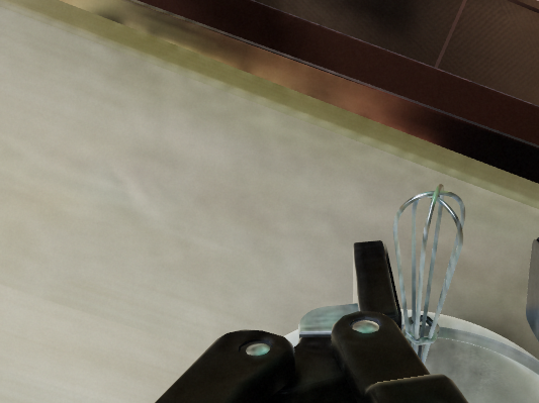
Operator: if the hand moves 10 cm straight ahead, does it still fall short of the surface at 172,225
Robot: no
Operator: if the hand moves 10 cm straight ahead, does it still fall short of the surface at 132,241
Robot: no
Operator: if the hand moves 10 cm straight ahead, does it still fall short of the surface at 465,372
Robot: no
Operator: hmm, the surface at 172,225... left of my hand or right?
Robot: left
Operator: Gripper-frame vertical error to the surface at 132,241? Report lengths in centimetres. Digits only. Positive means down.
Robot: 2.3
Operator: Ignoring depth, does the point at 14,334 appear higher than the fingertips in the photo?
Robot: no
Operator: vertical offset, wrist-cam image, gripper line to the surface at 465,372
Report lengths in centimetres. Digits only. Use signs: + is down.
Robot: 6.8
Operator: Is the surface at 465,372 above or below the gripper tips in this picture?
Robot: below
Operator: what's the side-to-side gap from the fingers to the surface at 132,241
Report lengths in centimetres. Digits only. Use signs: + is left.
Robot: 9.5
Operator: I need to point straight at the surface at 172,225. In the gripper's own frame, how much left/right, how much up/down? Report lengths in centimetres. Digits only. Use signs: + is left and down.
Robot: (8.1, 1.7)
